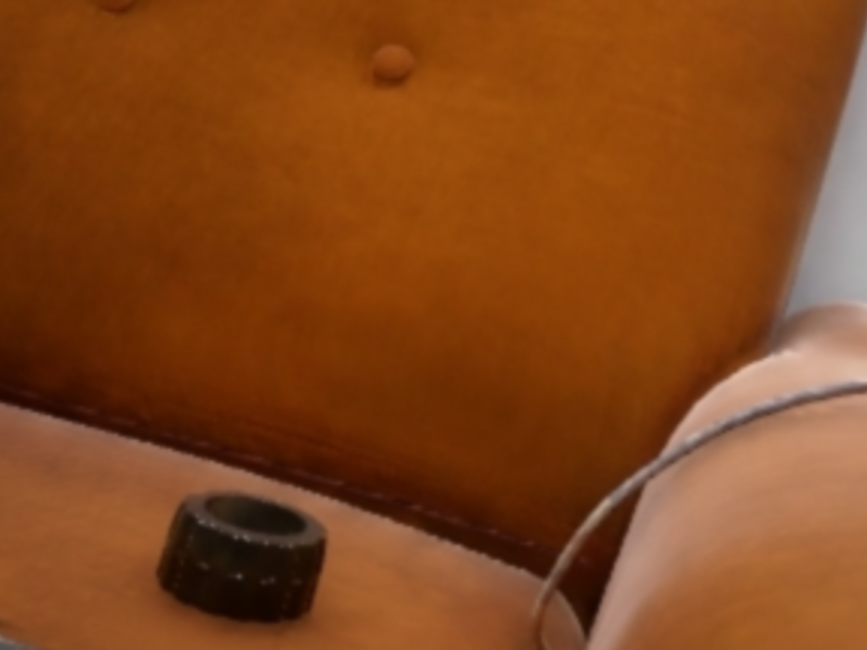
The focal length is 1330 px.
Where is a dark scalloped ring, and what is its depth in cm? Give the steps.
Position in the image: (233, 540)
Edge pixels: (166, 537), (318, 575)
Size in pixels = √((318 − 166)² + (575 − 537)²) = 157 px
True size ≈ 5.9 cm
Distance from the camera = focal length × true size / size in pixels = 1330 × 5.9 / 157 = 50.0 cm
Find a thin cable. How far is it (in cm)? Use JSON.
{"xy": [627, 489], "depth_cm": 52.6}
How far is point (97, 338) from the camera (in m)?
0.708
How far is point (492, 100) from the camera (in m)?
0.727
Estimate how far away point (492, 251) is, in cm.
69.2
